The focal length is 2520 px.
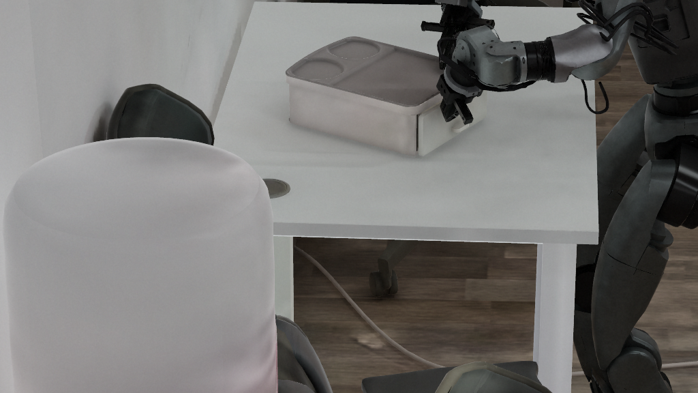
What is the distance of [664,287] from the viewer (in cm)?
506.0

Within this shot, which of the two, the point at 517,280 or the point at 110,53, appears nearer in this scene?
the point at 110,53

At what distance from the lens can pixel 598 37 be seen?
11.828 feet

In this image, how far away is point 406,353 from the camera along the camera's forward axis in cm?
481.0

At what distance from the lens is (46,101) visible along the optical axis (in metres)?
2.674

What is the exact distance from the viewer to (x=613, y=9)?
11.923 ft

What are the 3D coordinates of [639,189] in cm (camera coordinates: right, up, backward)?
(44.7, 1.1, -387.6)

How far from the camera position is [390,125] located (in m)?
3.796

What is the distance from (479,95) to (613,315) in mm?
466

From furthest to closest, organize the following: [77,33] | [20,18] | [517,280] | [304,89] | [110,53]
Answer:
1. [517,280]
2. [304,89]
3. [110,53]
4. [77,33]
5. [20,18]

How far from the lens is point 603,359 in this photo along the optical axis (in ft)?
13.144

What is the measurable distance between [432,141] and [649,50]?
36.1 centimetres

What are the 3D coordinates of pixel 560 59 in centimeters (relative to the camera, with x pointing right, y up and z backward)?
(30.1, 19.4, -358.5)

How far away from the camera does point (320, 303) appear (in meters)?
5.025

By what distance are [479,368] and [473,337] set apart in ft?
8.087

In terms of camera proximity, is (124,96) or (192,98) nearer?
(124,96)

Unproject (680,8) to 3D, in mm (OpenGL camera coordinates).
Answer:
(500, 283, -3801)

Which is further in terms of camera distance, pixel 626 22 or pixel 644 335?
pixel 644 335

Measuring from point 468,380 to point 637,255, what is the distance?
153.8cm

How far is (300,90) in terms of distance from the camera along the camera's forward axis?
3875mm

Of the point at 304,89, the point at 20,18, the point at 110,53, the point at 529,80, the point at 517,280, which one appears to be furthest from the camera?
the point at 517,280

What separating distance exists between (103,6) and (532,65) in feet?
2.582

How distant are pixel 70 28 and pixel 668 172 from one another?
4.365ft
